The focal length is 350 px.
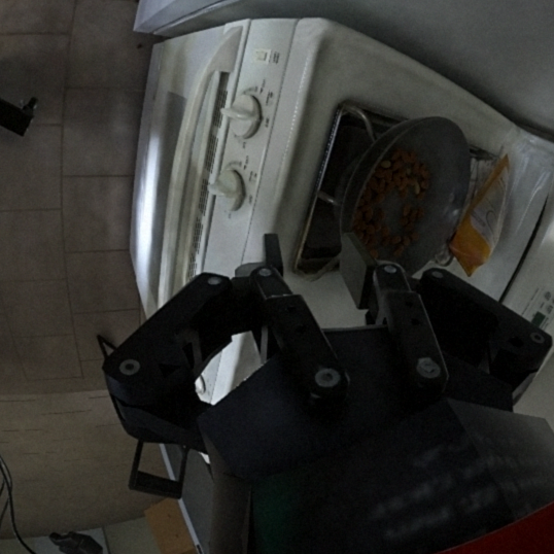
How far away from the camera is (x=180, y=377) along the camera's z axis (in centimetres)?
7.8

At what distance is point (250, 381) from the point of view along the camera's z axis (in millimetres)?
84

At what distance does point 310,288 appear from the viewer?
469 mm

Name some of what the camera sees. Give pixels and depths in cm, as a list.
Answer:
- grate [321, 272]: 40.3 cm
- burner knob [235, 193]: 37.6 cm

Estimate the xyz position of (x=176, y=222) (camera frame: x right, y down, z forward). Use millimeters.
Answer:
(-137, -73, 453)

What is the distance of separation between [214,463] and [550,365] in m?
0.993

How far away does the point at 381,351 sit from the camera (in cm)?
9.3

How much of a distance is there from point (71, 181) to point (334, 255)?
99.8cm

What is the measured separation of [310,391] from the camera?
2.86 inches

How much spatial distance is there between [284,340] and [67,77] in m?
1.163

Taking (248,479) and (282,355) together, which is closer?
(248,479)

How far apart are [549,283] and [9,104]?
4.453ft

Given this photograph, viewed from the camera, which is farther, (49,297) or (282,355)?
(49,297)

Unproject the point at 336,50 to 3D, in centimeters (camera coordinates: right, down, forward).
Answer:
(6.2, -21.8, 28.3)

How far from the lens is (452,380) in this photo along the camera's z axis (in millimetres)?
82

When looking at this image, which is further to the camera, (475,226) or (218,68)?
(475,226)

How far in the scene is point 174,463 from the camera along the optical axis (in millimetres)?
1617

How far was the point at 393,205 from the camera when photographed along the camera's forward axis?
394 mm
